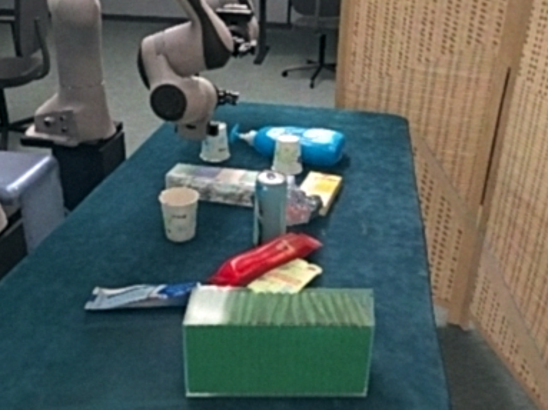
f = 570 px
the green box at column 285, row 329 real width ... 13.5 centimeters
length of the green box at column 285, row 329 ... 23.2 centimeters
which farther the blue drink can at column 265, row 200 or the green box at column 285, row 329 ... the blue drink can
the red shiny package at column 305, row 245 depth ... 100.9 centimeters
